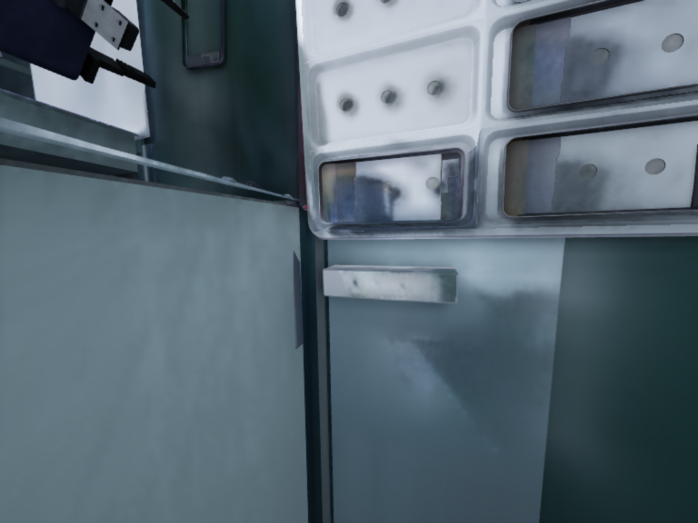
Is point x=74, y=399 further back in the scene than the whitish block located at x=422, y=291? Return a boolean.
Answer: False
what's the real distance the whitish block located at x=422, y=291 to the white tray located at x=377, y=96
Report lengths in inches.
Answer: 8.8
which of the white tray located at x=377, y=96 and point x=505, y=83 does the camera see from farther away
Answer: white tray located at x=377, y=96
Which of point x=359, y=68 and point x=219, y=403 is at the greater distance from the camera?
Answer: point x=359, y=68
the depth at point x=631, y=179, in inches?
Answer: 9.2
